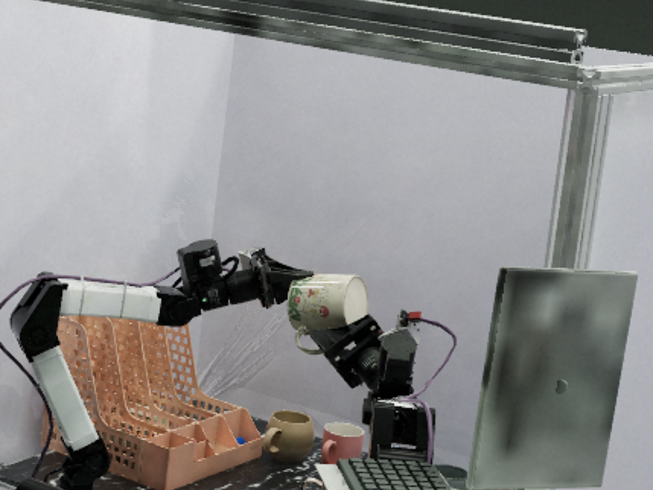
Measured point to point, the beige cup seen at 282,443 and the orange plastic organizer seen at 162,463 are 0.32 meters apart.
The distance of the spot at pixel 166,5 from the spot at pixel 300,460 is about 1.31 meters.
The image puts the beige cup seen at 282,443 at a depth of 3.12 meters.
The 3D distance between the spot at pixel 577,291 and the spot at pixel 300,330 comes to 1.07 meters.
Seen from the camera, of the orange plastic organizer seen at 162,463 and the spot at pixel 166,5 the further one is the orange plastic organizer seen at 162,463.
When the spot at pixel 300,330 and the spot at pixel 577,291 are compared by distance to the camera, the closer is the spot at pixel 577,291.
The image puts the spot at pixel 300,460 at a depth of 3.18 meters.
